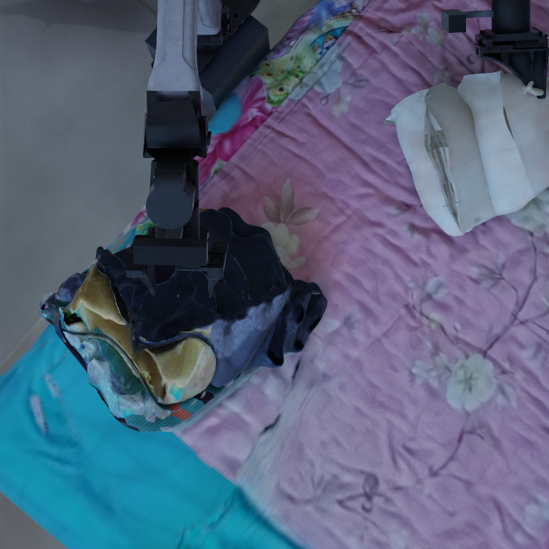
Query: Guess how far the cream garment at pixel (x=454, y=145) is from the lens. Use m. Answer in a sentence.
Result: The depth of the cream garment at pixel (x=454, y=145) is 2.04 m.
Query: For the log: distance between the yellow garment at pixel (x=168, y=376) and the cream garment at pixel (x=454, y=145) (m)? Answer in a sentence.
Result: Taking depth into account, the yellow garment at pixel (x=168, y=376) and the cream garment at pixel (x=454, y=145) are 0.55 m apart.
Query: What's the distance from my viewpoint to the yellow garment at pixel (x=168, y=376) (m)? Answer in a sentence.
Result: From the viewpoint of this photo, the yellow garment at pixel (x=168, y=376) is 1.94 m away.
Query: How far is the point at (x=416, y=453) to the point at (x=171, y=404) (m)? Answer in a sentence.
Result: The distance from the point at (x=416, y=453) to the point at (x=171, y=404) is 0.40 m.
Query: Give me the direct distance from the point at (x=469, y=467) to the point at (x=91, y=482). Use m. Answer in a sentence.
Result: The distance of the point at (x=469, y=467) from the point at (x=91, y=482) is about 0.58 m.
